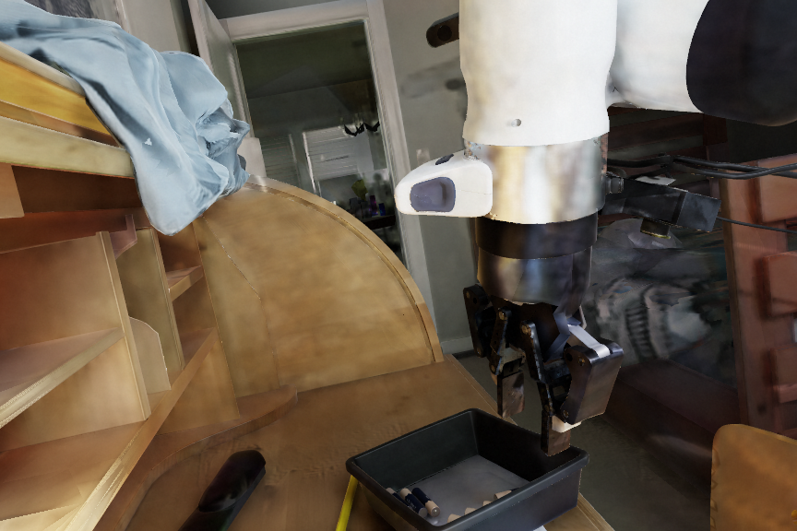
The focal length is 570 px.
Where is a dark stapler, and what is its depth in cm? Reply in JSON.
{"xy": [234, 497], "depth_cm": 61.6}
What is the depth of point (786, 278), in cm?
123.5
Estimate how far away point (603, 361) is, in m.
0.345
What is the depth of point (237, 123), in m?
0.556
